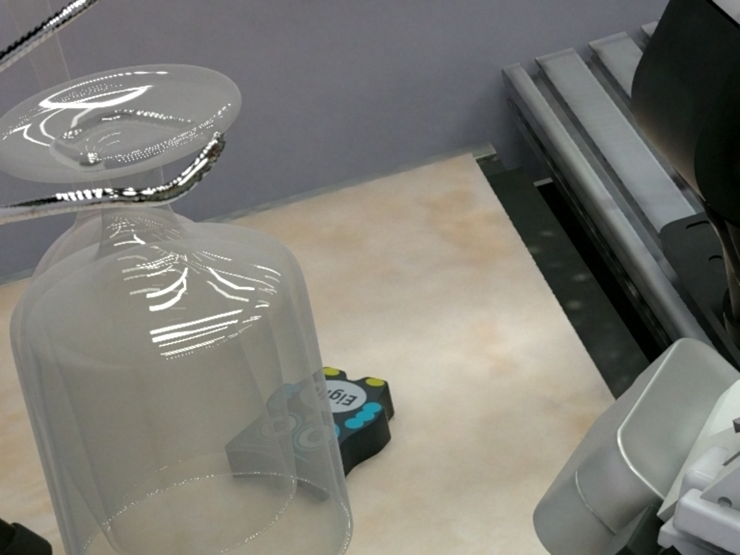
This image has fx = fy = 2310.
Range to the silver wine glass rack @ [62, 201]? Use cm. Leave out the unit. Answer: 46.9
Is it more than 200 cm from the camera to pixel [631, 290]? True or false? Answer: False
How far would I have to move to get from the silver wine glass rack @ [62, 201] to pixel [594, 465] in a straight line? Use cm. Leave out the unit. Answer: 15.4
